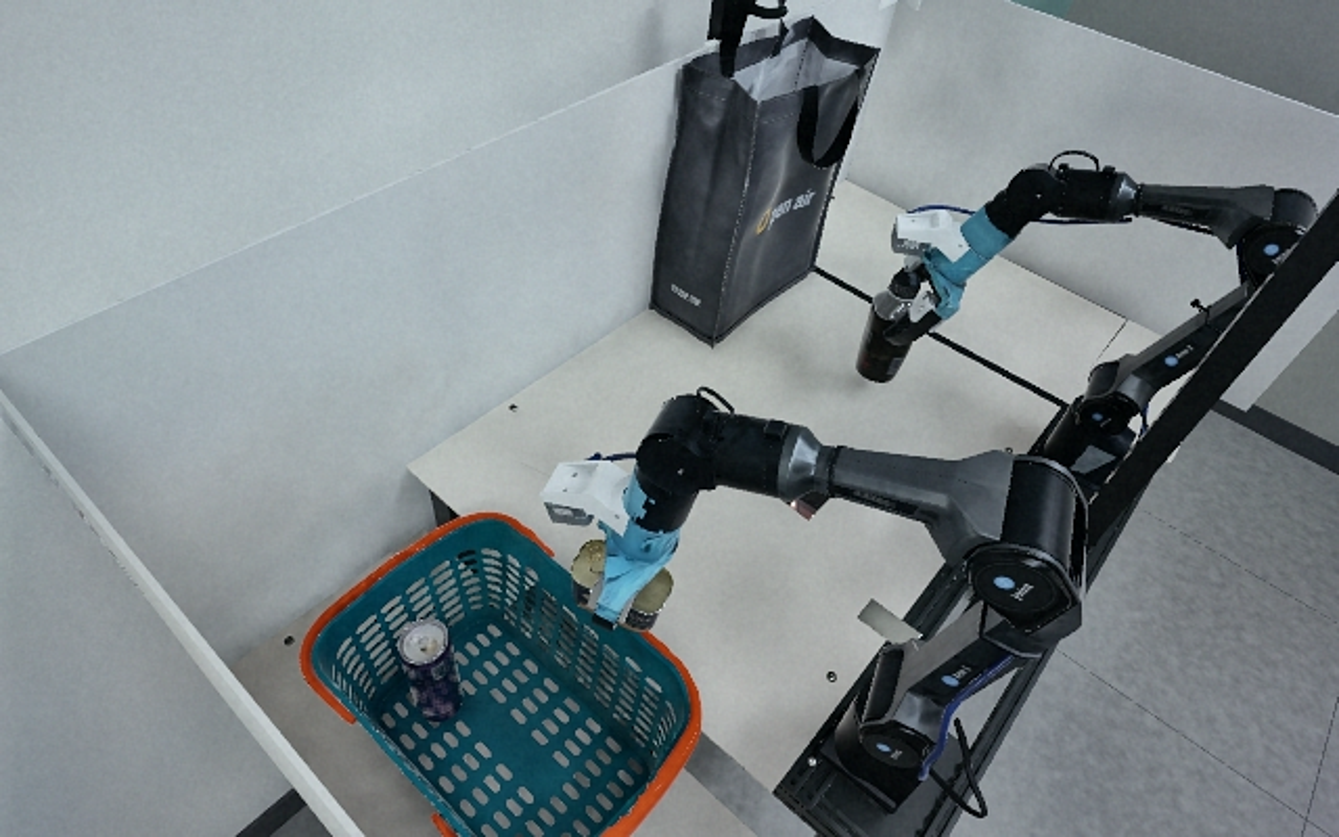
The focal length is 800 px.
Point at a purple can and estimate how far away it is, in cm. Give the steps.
Position in the image: (434, 643)
Opposite edges: (406, 678), (455, 662)
Size in the image = sqrt((455 - 406)**2 + (678 - 662)**2) = 52 px
True size ~ 5.5 cm
Depth = focal length * true size / size in the image = 800 * 5.5 / 52 = 84.6 cm
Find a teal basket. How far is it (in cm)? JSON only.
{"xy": [657, 779], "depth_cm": 75.9}
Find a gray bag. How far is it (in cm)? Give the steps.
Position in the image: (762, 220)
Opposite edges: (697, 338), (791, 25)
Size in the image = sqrt((791 - 697)**2 + (338 - 25)**2) = 327 px
True size ~ 47.3 cm
Depth = focal length * true size / size in the image = 800 * 47.3 / 327 = 115.7 cm
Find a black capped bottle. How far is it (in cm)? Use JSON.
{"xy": [883, 352], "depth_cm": 112.7}
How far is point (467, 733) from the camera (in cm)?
96.4
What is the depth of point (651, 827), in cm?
91.2
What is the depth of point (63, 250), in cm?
69.7
